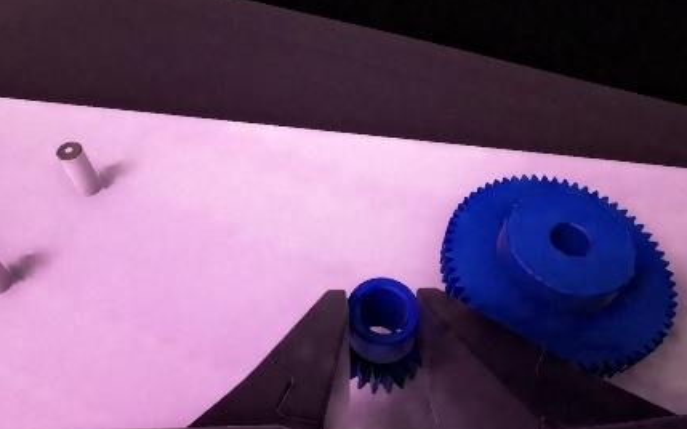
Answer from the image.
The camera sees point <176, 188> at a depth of 17 centimetres.
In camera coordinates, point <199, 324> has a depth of 14 centimetres.
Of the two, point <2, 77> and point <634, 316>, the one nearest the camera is point <634, 316>.
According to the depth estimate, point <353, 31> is 24 centimetres from the camera.
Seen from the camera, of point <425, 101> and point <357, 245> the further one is point <425, 101>.
